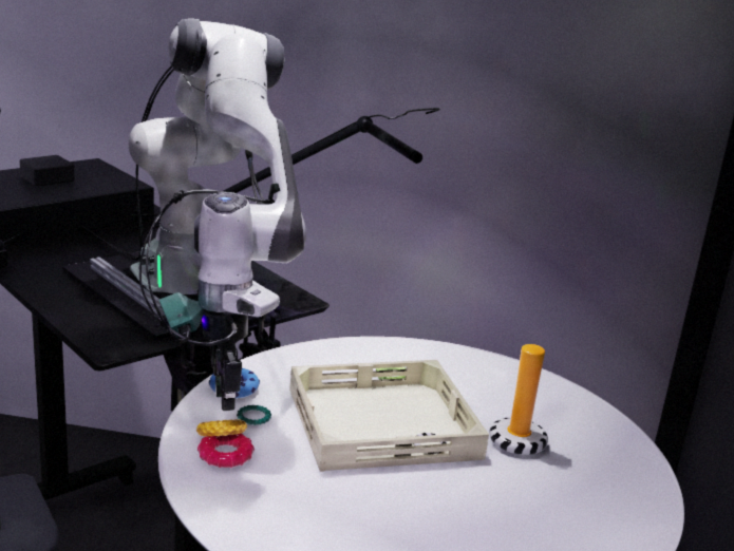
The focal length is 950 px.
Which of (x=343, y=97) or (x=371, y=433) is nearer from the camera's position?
(x=371, y=433)

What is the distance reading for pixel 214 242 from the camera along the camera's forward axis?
1469mm

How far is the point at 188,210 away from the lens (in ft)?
6.76

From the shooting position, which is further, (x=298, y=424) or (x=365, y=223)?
(x=365, y=223)

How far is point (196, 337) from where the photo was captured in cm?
197.4

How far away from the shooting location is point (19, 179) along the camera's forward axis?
2.65m

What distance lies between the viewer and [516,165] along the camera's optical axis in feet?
9.95

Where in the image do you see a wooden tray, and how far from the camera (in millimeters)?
[399, 409], 1812 millimeters

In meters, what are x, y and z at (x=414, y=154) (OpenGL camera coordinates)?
(0.110, 0.282, -2.233)

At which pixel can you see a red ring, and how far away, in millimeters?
(245,442), 1614 millimeters

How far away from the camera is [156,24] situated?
300.5cm

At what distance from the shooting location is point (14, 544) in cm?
224.9

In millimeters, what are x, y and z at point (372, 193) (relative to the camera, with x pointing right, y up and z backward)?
(16, 267, -3120)

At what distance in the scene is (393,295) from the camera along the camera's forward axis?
323.9cm

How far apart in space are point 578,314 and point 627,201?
1.341ft

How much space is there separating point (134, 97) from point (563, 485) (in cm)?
206.2

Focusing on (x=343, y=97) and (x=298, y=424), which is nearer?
(x=298, y=424)

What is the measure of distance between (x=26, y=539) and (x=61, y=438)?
2.551ft

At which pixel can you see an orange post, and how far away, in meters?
[510,433], 1.722 meters

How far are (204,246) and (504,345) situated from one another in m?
1.94
